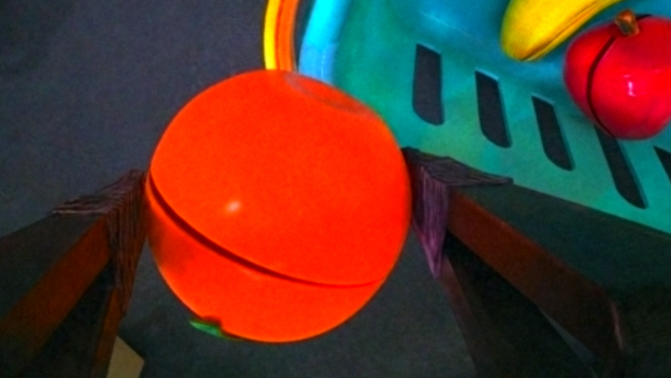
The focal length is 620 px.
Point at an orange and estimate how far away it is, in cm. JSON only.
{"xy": [326, 220], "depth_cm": 11.2}
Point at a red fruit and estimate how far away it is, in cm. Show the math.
Pixel: (653, 93)
Edges: (619, 139), (670, 18)
Apparent span = √((670 − 619)² + (139 − 18)²) = 131 px
Actual span ≈ 5.6 cm
Distance = focal length × actual span ÷ apparent span = 620 × 5.6 ÷ 131 = 26.5 cm
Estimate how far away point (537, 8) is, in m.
0.27
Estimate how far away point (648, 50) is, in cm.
25.4
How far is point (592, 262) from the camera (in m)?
0.08
